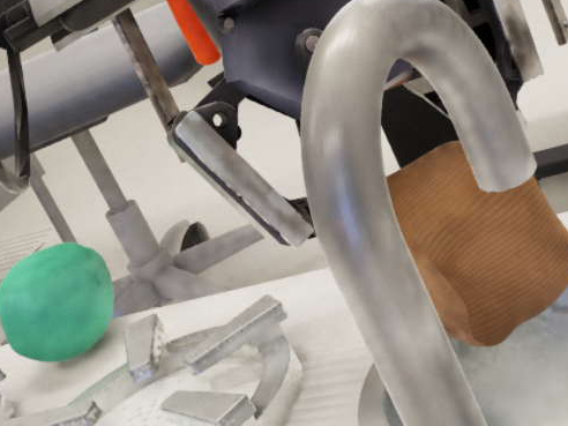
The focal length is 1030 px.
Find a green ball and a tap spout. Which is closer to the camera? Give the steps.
Green ball: pixel (45, 291), depth ≈ 53.4 cm
Tap spout: pixel (391, 326), depth ≈ 24.6 cm
Depths: 24.6 < 53.4
Closer to the camera: tap spout
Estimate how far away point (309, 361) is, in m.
0.458
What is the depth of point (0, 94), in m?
1.408
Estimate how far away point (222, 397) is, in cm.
40.2
